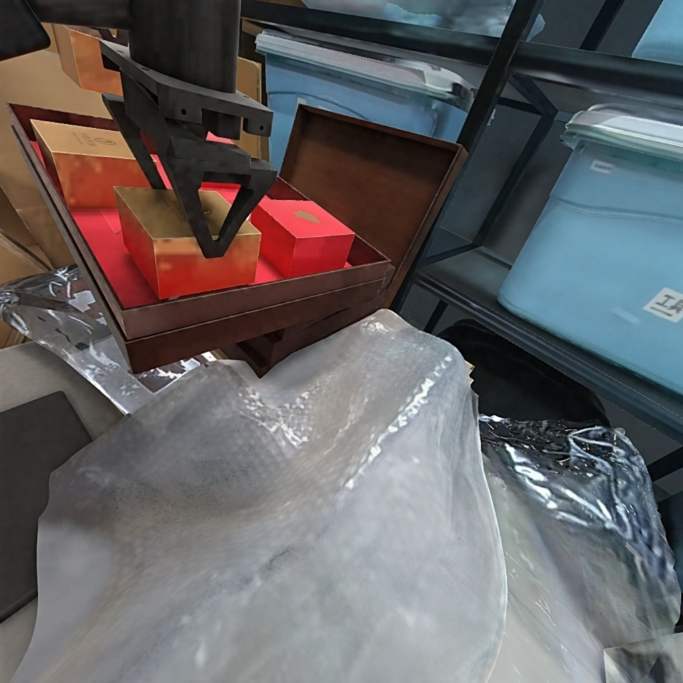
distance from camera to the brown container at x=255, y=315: 0.240 m
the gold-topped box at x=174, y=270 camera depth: 0.213 m
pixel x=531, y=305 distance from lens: 0.485 m
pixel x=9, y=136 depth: 0.420 m
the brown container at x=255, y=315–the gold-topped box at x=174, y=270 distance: 0.065 m
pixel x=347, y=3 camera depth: 0.481 m
